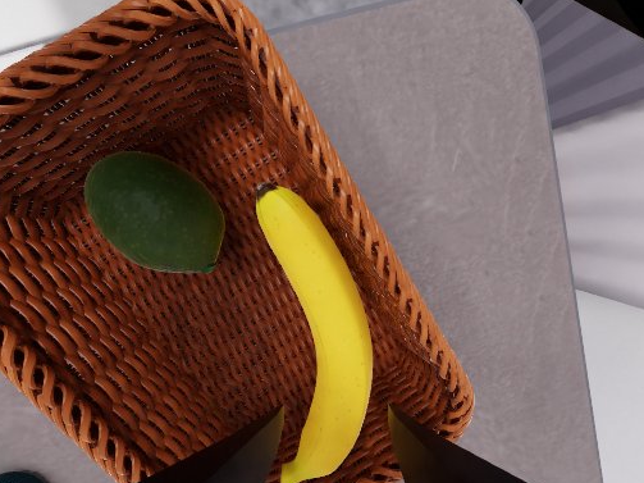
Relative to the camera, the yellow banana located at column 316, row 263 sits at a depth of 5.7 in.
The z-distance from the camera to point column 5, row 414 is 7.9 in.
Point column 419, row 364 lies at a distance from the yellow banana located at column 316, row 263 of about 4.6 in.
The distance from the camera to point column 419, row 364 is 6.9 in.
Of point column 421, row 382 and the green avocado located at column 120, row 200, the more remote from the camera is point column 421, row 382.
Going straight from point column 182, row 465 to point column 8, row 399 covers 9.0 in.
